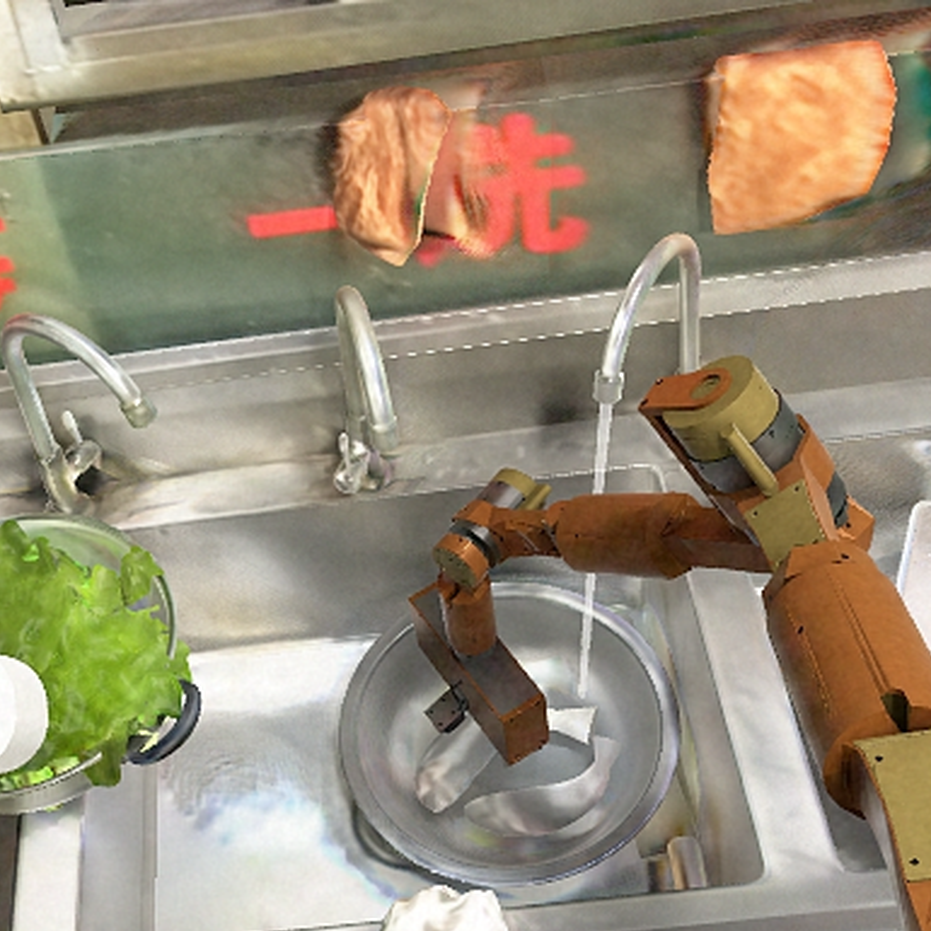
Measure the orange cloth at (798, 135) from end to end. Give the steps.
Real span ≈ 13.2 cm
Endpoints: (713, 146), (891, 125)
Span in pixels = √((891 - 713)² + (146 - 125)²) = 179 px
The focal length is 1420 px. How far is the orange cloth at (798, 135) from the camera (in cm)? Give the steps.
Depth = focal length × real span / span in pixels = 1420 × 13.2 / 179 = 104.7 cm
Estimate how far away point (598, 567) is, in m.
1.008
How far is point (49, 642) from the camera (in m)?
1.142
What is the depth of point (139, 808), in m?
1.352
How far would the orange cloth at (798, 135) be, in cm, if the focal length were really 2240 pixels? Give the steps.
Depth = focal length × real span / span in pixels = 2240 × 13.2 / 179 = 165.2 cm
